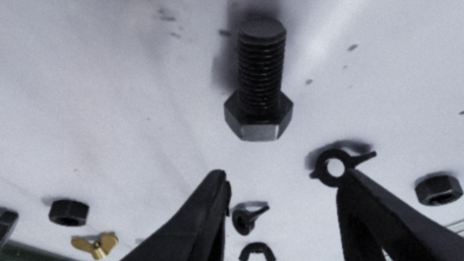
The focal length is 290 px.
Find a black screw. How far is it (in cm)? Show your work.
Position in the image: (265, 99)
Endpoints: (258, 16), (258, 141)
Apparent size = 141 - 16 = 125 px
Physical size ~ 4.2 cm
Distance = focal length * physical size / apparent size = 290 * 4.2 / 125 = 9.7 cm
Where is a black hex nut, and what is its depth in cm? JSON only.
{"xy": [71, 215], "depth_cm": 20.4}
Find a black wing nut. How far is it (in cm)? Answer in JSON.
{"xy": [334, 182], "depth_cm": 15.8}
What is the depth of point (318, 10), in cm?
9.4
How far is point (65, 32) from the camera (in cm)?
9.9
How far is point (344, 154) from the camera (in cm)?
15.4
